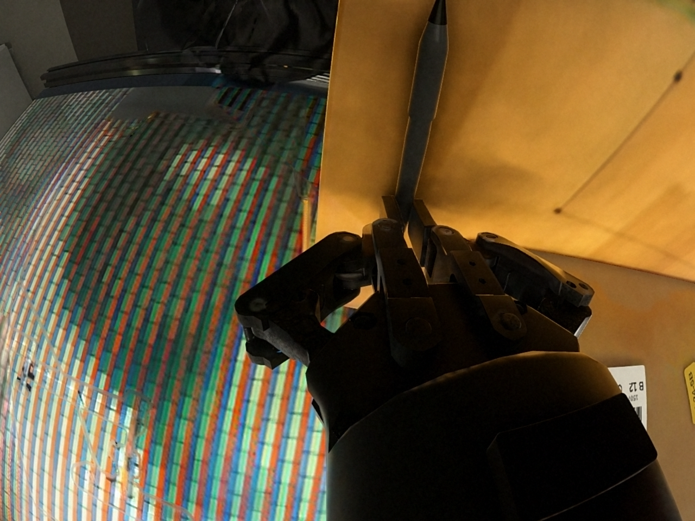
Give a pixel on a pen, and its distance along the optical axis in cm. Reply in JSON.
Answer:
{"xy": [418, 100], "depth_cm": 10.0}

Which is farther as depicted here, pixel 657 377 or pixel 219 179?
pixel 219 179

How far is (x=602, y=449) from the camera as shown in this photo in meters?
0.024

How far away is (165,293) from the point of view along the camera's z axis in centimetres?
55.8

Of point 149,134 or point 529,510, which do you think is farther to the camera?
point 149,134

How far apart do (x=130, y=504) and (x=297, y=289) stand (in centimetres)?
65.4

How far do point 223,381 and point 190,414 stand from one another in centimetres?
9.3

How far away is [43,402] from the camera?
0.401 meters

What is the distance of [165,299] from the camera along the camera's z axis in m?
0.552

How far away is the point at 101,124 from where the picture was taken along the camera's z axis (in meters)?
0.756

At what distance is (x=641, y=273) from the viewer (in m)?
0.176

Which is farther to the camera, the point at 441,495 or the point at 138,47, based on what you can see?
the point at 138,47

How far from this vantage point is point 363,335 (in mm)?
85

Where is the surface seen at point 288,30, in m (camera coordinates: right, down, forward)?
(-0.187, -0.731, 0.793)

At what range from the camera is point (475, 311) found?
87 mm

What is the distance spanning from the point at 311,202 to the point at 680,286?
26.16 inches

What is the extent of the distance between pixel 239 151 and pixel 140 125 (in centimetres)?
39.2

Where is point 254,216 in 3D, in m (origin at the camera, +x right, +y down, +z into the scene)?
(-0.203, -0.096, 0.657)
